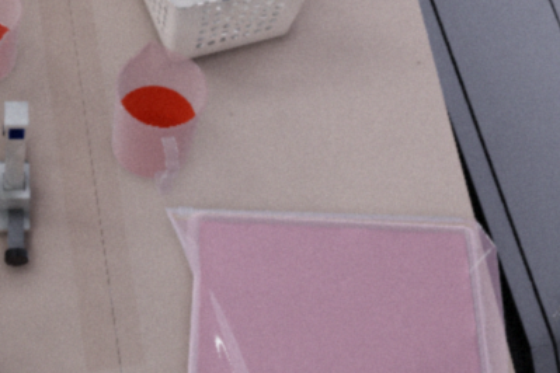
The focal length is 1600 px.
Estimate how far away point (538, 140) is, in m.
2.143
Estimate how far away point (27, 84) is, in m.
1.718
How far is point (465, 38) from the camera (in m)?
2.208
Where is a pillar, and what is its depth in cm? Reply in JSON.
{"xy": [14, 131], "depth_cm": 152.1}
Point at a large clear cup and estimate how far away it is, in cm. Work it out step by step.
Pixel: (171, 118)
Opposite edges: (133, 174), (174, 52)
Apparent span = sqrt((174 - 133)^2 + (174 - 52)^2) = 129 px
True span ≈ 13.9 cm
Distance = focal length * true span / apparent span = 1600 * 13.9 / 129 = 172.4 cm
